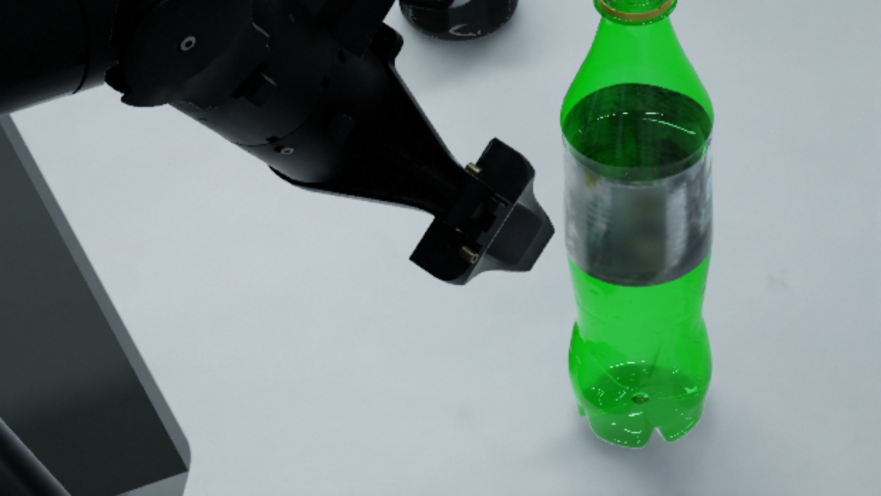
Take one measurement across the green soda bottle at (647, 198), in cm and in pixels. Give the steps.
Actual span ≈ 6.2 cm
Edges: (563, 198), (712, 198)
Span in the image = 712 − 563 = 149 px
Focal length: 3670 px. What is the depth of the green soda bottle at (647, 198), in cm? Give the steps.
Distance = focal length × actual span / span in the image = 3670 × 6.2 / 149 = 152.7 cm
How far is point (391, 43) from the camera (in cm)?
137.9
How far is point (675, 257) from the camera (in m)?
1.52
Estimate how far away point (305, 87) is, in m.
1.32
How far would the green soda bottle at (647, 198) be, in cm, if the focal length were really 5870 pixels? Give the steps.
Distance = focal length × actual span / span in the image = 5870 × 6.2 / 149 = 244.3 cm
